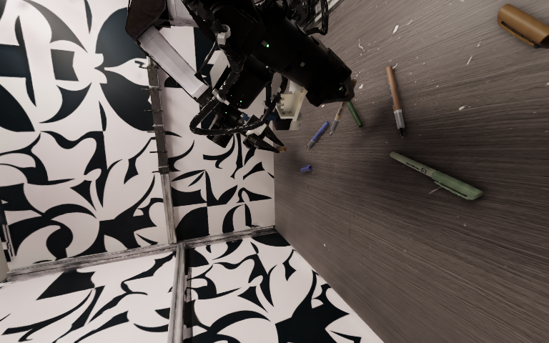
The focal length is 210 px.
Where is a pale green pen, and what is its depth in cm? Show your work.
Location: (409, 162)
Endpoints: (391, 152), (433, 173)
Size in the image = sqrt((433 - 391)^2 + (173 - 152)^2) = 47 px
Real size ≈ 7.7 cm
Distance = focal length * real size / size in the image = 210 * 7.7 / 47 = 34.4 cm
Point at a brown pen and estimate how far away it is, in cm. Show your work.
Location: (397, 114)
Endpoints: (388, 66), (403, 137)
Size in the image = sqrt((403 - 388)^2 + (137 - 66)^2) = 73 px
Real size ≈ 12.5 cm
Distance = focal length * real size / size in the image = 210 * 12.5 / 73 = 36.0 cm
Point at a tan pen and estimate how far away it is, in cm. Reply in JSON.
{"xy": [339, 112], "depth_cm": 41.1}
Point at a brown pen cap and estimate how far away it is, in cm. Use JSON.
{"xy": [507, 16], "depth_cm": 22.5}
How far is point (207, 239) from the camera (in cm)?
91.9
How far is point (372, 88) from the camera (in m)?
0.410
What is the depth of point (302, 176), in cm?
70.1
